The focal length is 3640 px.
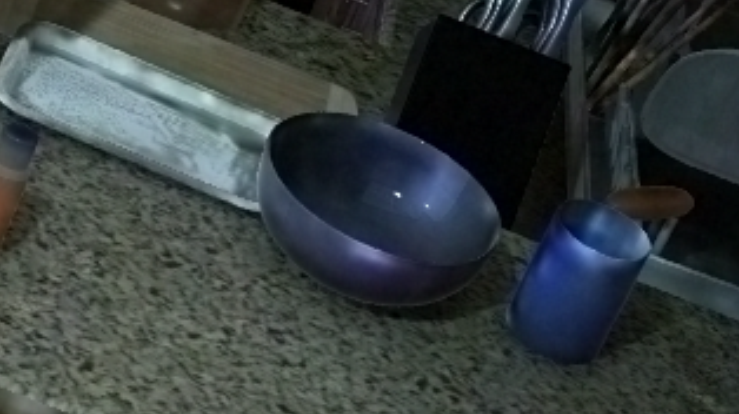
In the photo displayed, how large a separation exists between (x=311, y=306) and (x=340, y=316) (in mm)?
24

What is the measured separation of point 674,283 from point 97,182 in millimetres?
599

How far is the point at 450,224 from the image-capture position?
304.3 centimetres

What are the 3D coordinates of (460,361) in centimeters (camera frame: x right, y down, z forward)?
(7.3, 12.4, 293.5)

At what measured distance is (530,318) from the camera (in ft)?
9.793

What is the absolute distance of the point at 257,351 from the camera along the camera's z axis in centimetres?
283.1

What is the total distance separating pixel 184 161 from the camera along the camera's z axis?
9.908ft

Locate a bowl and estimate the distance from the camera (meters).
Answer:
(413, 205), 3.060 meters

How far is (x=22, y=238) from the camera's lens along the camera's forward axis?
2.834 meters

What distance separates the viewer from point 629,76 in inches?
137.94

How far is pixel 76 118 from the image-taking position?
300.9 centimetres

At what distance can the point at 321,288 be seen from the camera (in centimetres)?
294.5

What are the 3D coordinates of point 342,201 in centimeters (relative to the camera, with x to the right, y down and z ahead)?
(-2.3, -0.5, 305.3)

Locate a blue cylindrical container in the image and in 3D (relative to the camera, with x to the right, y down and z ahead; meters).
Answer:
[584, 309], at (0.175, 0.083, 2.965)
